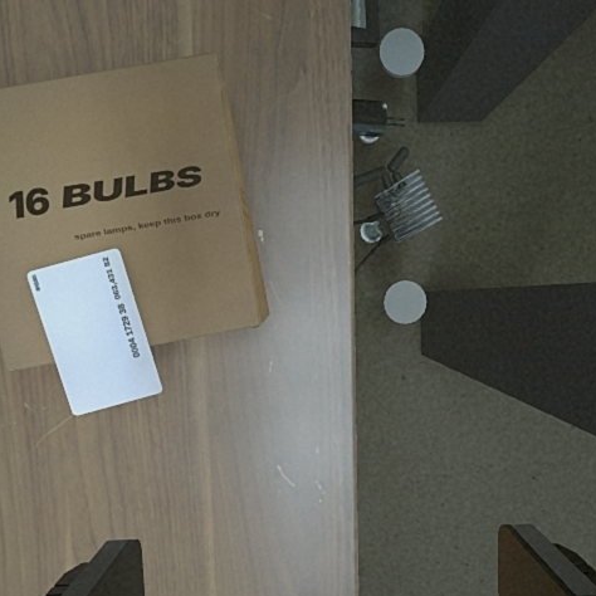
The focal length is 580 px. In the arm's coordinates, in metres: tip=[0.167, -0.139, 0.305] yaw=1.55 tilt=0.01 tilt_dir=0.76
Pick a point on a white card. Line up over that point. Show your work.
White card: pixel (123, 369)
Spot straight below the gripper: (307, 386)
Error right in the image ≈ -0.107 m
Error up in the image ≈ 0.028 m
Image right, in the arm's axes = (cos(yaw), sin(yaw)) = (cos(1.55), sin(1.55)) = (0.021, 1.000)
Image up, in the arm's axes = (-sin(yaw), cos(yaw)) = (-1.000, 0.021)
Move = error right × image right + error up × image up = -0.107 × (0.021, 1.000) + 0.028 × (-1.000, 0.021) = (-0.030, -0.106) m
Target = tip + move = (0.167, -0.139) + (-0.030, -0.106) = (0.137, -0.245) m
Length of the move = √((-0.030)² + (-0.106)²) = 0.110 m
Lined up before moving (within 0.02 m)? 0.110 ≥ 0.02, so no
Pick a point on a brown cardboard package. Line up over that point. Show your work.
Brown cardboard package: pixel (28, 201)
Spot straight below the gripper: (307, 386)
Error right in the image ≈ -0.154 m
Error up in the image ≈ 0.124 m
Image right, in the arm's axes = (cos(yaw), sin(yaw)) = (cos(1.55), sin(1.55)) = (0.021, 1.000)
Image up, in the arm's axes = (-sin(yaw), cos(yaw)) = (-1.000, 0.021)
Move = error right × image right + error up × image up = -0.154 × (0.021, 1.000) + 0.124 × (-1.000, 0.021) = (-0.127, -0.151) m
Target = tip + move = (0.167, -0.139) + (-0.127, -0.151) = (0.040, -0.290) m
Length of the move = √((-0.127)² + (-0.151)²) = 0.197 m
Lined up before moving (within 0.02 m)? 0.197 ≥ 0.02, so no
